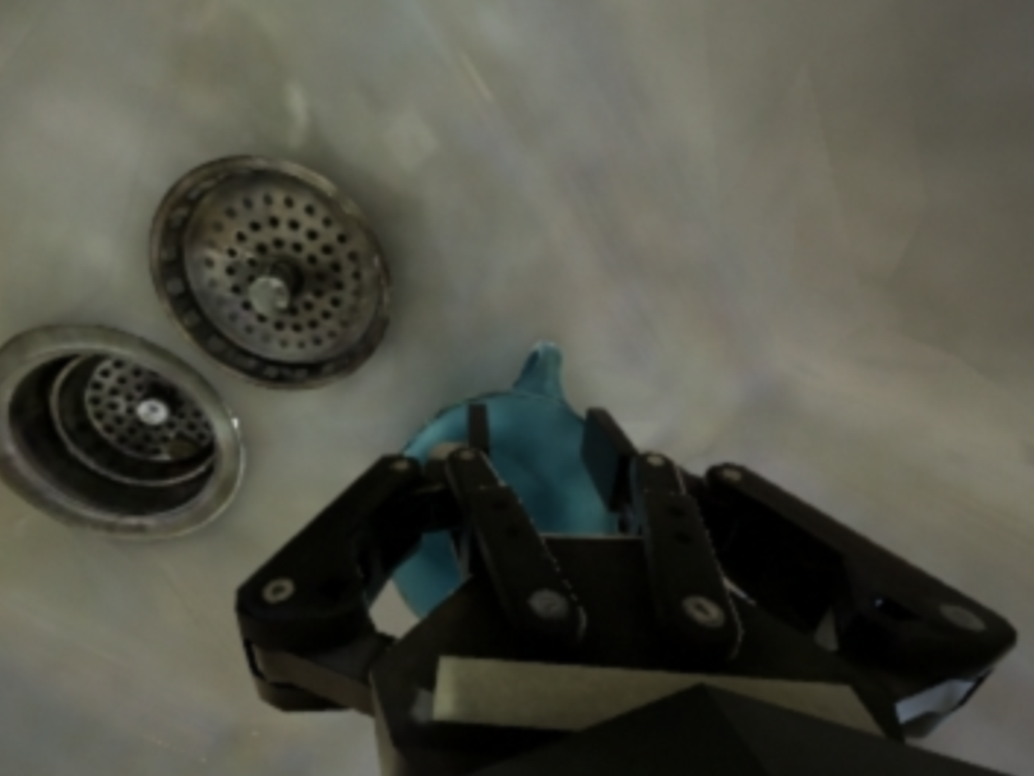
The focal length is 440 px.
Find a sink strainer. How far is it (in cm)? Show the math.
Location: (288, 265)
Opposite edges: (149, 272), (388, 272)
Size in the image = 388 - 149 = 239 px
Real size: about 8.2 cm
Depth = focal length * real size / size in the image = 440 * 8.2 / 239 = 15.1 cm
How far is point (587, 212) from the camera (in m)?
0.18
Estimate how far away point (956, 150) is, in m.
0.09
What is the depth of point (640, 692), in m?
0.06
